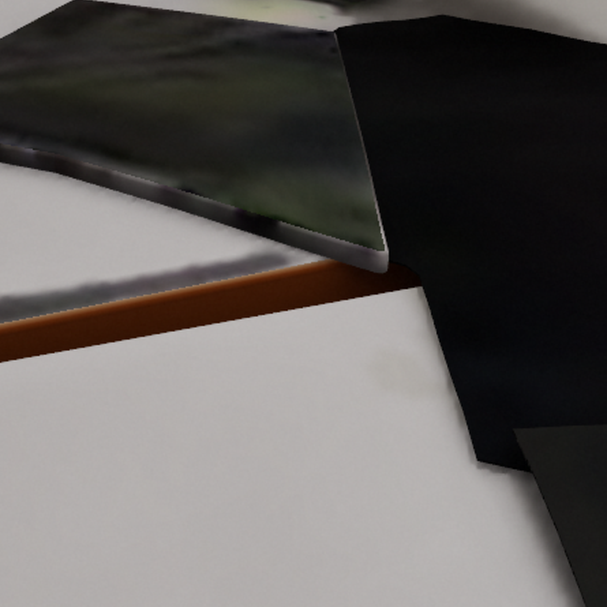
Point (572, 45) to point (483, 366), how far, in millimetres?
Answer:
234
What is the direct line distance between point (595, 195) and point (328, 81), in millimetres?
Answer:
110
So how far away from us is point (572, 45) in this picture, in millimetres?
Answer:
396
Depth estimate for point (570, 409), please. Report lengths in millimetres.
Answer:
198
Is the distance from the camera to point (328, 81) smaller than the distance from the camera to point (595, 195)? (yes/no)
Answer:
No.
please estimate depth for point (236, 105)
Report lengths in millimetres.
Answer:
321
